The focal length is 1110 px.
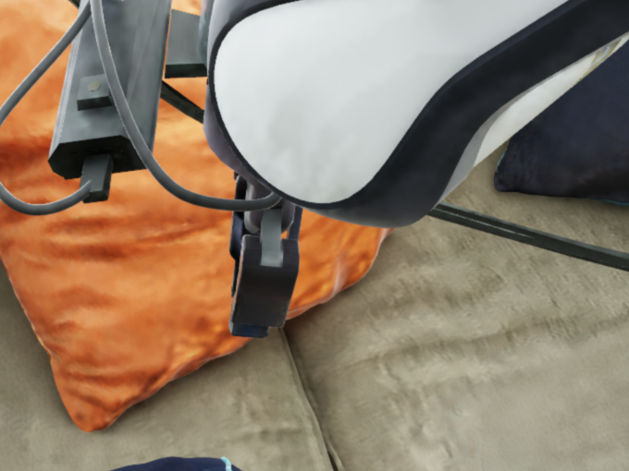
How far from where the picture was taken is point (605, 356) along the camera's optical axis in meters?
1.073

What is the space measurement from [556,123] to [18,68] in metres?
0.537

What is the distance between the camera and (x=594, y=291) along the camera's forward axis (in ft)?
3.672

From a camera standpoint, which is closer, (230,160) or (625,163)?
(230,160)

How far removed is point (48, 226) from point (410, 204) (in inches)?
26.38

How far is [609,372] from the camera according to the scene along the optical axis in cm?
106.3

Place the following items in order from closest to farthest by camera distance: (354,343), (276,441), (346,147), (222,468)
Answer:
(346,147), (222,468), (276,441), (354,343)

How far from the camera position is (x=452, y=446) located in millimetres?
1002

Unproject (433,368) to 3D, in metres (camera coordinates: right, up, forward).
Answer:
(0.112, -0.126, 1.049)

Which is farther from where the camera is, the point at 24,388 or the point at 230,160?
the point at 24,388

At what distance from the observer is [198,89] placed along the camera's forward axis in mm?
958

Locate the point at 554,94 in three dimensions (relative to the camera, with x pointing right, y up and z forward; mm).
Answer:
(80, 47, 373)

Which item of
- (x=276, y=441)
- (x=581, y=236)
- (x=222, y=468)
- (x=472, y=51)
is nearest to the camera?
(x=472, y=51)

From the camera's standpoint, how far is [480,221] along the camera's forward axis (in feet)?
1.652

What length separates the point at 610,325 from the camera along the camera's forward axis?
43.12 inches

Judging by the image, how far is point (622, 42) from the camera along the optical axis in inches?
15.87

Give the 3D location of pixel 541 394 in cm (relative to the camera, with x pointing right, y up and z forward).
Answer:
(21.2, -14.9, 104.1)

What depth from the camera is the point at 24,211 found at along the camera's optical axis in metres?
0.431

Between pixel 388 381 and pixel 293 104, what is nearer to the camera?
pixel 293 104

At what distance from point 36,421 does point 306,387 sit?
0.250 meters

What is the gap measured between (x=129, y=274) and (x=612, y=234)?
51.4 cm

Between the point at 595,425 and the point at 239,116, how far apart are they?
772 millimetres

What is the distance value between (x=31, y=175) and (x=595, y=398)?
1.814 feet
